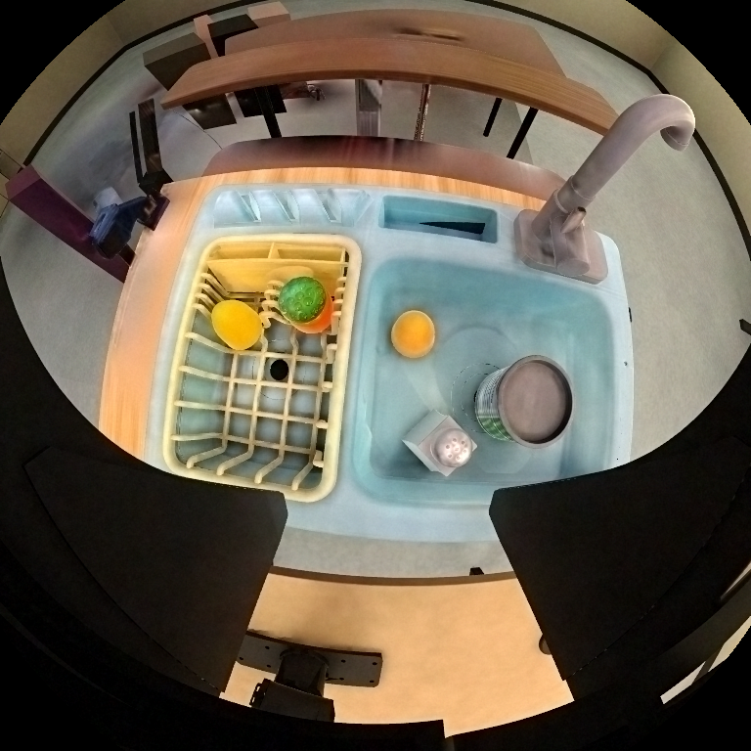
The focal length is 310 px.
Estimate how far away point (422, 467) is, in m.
0.25
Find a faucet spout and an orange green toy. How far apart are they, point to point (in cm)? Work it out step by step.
Faucet spout: at (629, 131), depth ≈ 8.5 cm
Orange green toy: at (297, 300), depth ≈ 19.4 cm
Difference across the image ≈ 19.7 cm
Depth difference = 19.4 - 8.5 = 10.9 cm
Total distance = √(difference across the image² + depth difference²) = √(19.7² + 10.9²) = 22.5 cm
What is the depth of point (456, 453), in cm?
17.5
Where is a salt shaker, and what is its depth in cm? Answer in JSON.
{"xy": [430, 438], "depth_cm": 19.6}
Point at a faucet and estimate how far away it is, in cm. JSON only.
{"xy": [563, 225], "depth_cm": 16.1}
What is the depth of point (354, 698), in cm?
27.4
